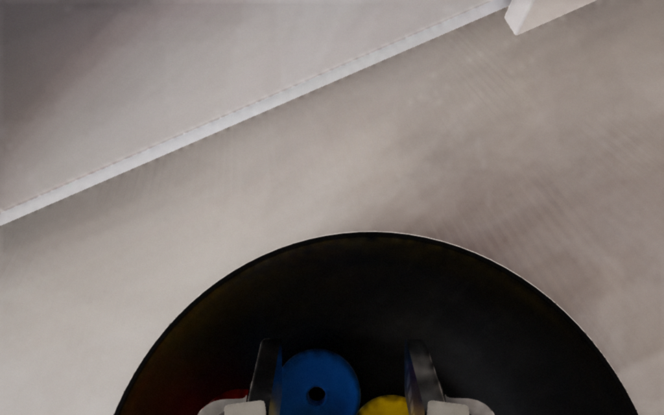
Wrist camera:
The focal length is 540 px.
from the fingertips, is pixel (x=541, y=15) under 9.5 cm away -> nope
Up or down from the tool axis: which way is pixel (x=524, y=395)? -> Move the gripper down.
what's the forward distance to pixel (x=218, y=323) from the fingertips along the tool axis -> 2.3 cm.
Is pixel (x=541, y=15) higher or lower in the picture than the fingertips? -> Pixel (x=541, y=15) is higher in the picture.
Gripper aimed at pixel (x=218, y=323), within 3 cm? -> nope
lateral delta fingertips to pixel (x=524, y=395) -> Something like 7.1 cm to the right.
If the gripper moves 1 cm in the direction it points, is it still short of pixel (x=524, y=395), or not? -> yep
